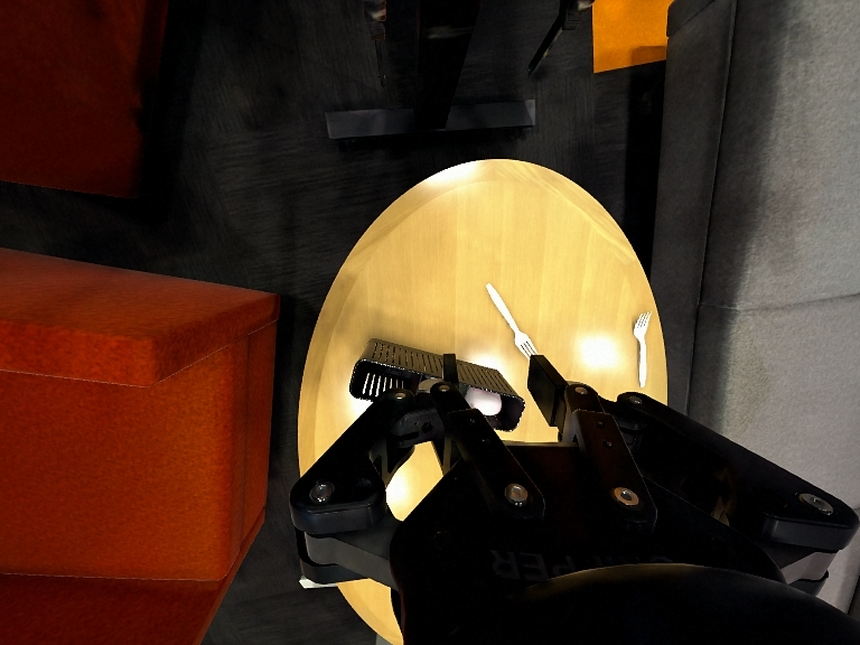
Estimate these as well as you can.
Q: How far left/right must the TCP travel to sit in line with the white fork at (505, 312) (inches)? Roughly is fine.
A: Should be 3 inches to the right.
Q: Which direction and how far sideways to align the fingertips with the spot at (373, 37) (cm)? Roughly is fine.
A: It's 10 centimetres to the left.
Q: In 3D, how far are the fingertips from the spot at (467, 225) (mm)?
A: Around 354 millimetres to the spot at (467, 225).
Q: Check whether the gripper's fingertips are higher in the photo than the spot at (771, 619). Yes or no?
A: Yes.
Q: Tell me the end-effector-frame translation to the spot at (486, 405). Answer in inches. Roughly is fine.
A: Go 2 inches to the right, 7 inches down and 9 inches forward.
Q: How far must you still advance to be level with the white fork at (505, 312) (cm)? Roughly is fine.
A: 33 centimetres in the pointing direction.
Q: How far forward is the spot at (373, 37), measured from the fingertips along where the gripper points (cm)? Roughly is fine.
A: Estimated 22 centimetres.
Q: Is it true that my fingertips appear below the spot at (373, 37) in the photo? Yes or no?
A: Yes.
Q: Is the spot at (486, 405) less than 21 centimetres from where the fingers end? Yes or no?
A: no
